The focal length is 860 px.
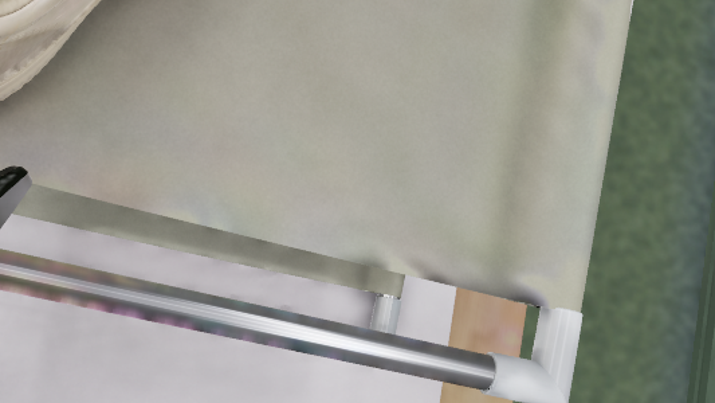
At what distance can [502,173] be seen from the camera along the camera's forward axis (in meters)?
0.299

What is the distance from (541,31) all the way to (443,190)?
0.224 feet

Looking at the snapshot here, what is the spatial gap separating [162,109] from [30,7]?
0.222 ft

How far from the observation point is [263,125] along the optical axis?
0.908 ft

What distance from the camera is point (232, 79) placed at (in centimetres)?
27.5

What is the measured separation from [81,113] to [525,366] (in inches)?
6.46

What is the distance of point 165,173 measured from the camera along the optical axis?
0.266 metres

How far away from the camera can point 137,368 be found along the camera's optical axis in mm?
439

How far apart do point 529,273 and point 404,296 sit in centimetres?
19.3

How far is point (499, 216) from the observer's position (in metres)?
0.297

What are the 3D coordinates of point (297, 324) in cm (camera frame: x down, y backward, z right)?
(3.8, -26.8, -1.9)

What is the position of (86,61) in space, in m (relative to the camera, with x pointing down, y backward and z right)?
(-0.043, -0.262, -0.083)

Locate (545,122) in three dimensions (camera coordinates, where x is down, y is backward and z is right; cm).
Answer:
(-2.7, -30.4, 6.5)

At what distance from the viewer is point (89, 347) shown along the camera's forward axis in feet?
1.420

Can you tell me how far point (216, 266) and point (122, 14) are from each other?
0.210 meters

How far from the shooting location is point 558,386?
0.952 feet

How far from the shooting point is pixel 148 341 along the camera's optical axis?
442mm
